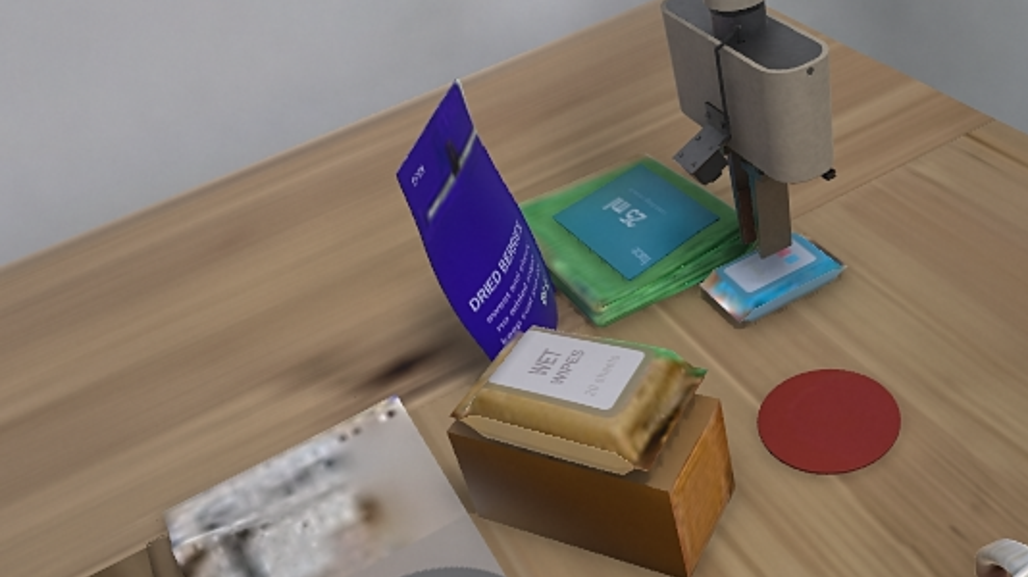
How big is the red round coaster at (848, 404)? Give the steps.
True size ≈ 9.2 cm
Edge pixels: (757, 422), (900, 422)
Size in the image = 900 - 757 = 143 px
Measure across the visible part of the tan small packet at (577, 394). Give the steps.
True size ≈ 7.6 cm
Edge pixels: (560, 457), (594, 336)
Size in the image = √((594 - 560)² + (457 - 336)²) = 126 px
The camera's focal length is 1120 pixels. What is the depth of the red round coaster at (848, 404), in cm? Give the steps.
Depth = focal length × true size / size in the image = 1120 × 9.2 / 143 = 72.1 cm
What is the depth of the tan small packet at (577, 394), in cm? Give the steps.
Depth = focal length × true size / size in the image = 1120 × 7.6 / 126 = 67.6 cm
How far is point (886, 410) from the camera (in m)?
0.727
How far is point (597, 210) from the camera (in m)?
0.917
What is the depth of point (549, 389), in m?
0.636
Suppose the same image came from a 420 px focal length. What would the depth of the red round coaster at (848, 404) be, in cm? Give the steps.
Depth = focal length × true size / size in the image = 420 × 9.2 / 143 = 27.0 cm
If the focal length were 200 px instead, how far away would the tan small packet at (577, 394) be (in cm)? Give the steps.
Depth = focal length × true size / size in the image = 200 × 7.6 / 126 = 12.1 cm
